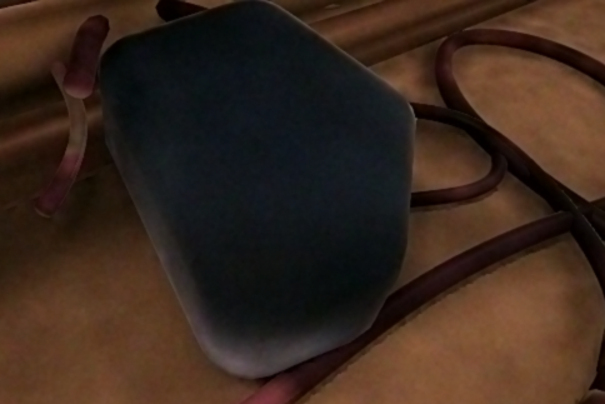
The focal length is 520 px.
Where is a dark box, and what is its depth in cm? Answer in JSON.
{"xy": [321, 223], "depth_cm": 20.1}
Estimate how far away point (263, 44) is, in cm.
28.3
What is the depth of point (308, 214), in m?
0.203
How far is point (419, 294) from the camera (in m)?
0.261
